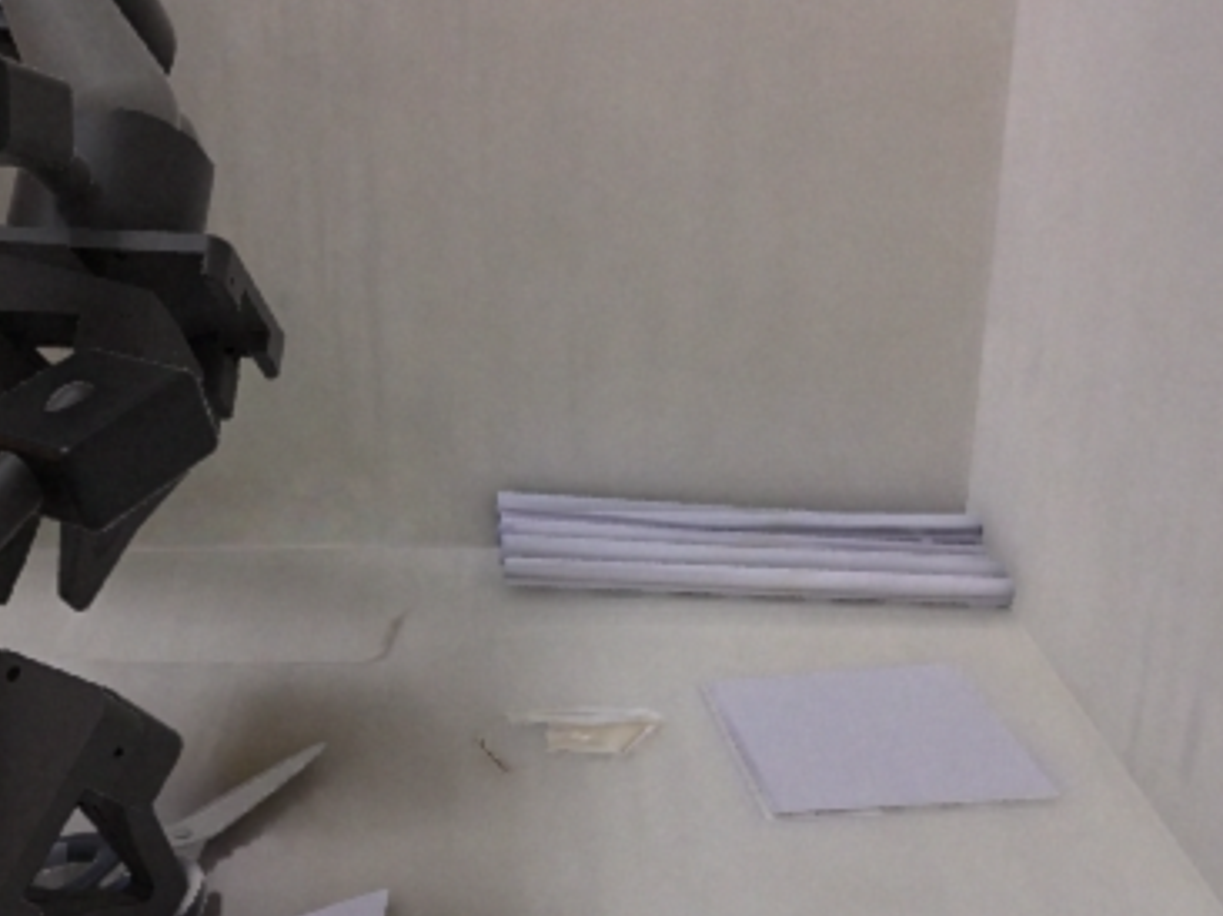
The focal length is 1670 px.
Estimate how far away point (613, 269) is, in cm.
69.1
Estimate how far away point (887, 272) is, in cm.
70.0
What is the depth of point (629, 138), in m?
0.669
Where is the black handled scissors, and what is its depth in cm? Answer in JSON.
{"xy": [235, 804], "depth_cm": 51.4}
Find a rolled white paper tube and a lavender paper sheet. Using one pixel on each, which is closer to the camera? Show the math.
Rolled white paper tube: at (970, 529), depth ≈ 72.3 cm
Lavender paper sheet: at (857, 733), depth ≈ 58.0 cm
Depths: 58.0 < 72.3
Answer: lavender paper sheet
